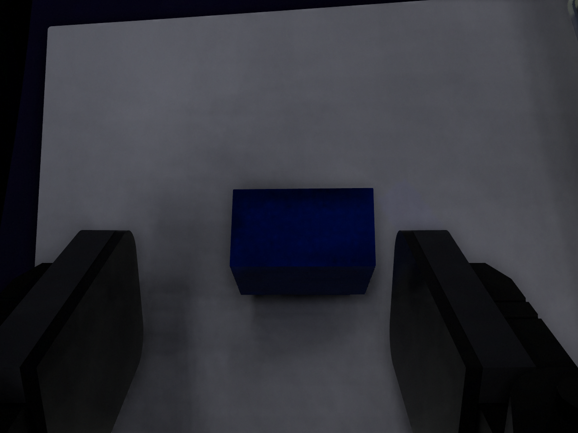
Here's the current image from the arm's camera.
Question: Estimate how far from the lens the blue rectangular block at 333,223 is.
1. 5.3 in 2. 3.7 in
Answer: 2

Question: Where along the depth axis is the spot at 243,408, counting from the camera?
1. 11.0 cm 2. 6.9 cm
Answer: 1

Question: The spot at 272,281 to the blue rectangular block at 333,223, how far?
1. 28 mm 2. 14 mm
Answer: 2

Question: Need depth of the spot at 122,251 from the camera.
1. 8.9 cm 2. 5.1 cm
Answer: 1

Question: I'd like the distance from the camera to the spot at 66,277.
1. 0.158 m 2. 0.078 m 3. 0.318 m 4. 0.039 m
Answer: 2

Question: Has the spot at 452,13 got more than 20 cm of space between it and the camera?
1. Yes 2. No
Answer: 2

